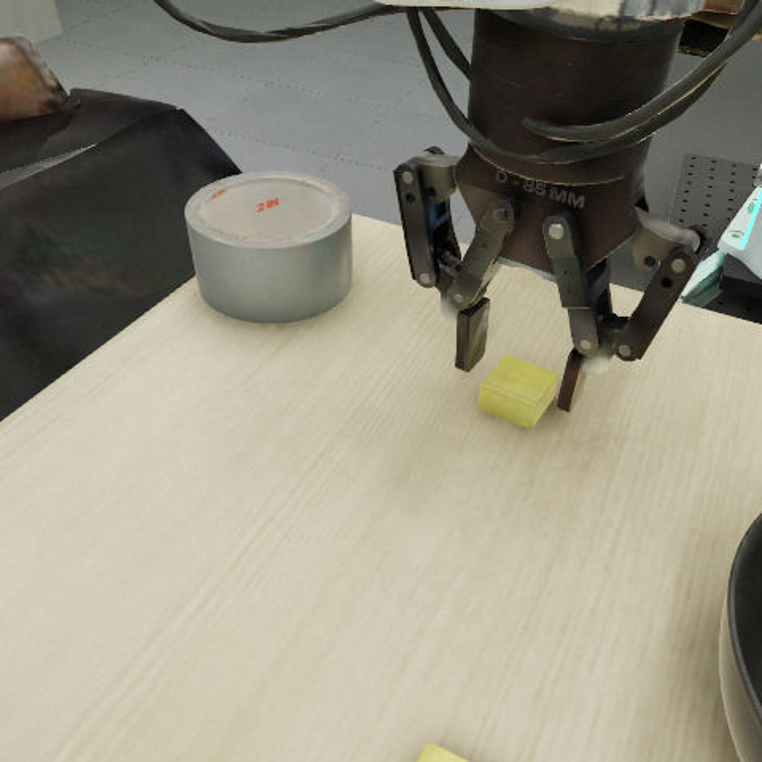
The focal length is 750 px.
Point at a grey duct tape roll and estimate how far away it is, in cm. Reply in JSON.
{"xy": [244, 228], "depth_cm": 47.4}
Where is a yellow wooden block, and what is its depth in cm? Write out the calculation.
Position in the image: (528, 387)
Endpoints: (486, 378), (550, 404)
Apparent size = sqrt((550 - 486)^2 + (404 - 378)^2) = 69 px
True size ≈ 3.8 cm
Distance from the camera = focal length * true size / apparent size = 750 * 3.8 / 69 = 41.3 cm
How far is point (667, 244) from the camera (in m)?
0.30
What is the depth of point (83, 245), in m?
0.64
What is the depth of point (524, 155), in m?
0.28
